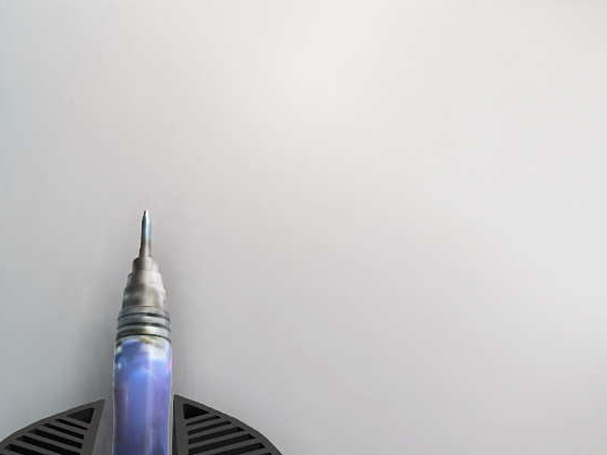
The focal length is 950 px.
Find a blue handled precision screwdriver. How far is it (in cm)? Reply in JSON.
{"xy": [147, 300], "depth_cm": 18.1}
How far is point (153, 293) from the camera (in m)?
0.182
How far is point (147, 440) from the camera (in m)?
0.171
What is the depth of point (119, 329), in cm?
18.1
